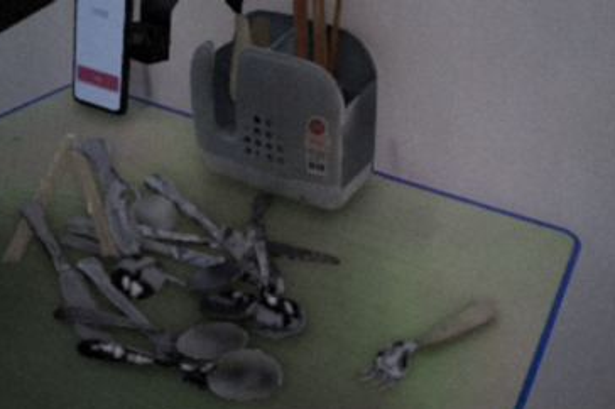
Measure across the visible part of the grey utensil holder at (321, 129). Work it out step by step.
Actual size ≈ 18.5 cm
Edges: (189, 81), (374, 128)
Size in the image = √((374 - 189)² + (128 - 81)²) = 191 px
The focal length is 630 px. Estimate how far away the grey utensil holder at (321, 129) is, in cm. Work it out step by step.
Depth = focal length · actual size / size in the image = 630 · 18.5 / 191 = 61.0 cm
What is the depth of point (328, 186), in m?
0.601
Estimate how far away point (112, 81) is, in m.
0.732
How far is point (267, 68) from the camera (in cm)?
56.1
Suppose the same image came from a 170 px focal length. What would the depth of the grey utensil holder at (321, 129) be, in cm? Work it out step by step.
Depth = focal length · actual size / size in the image = 170 · 18.5 / 191 = 16.5 cm
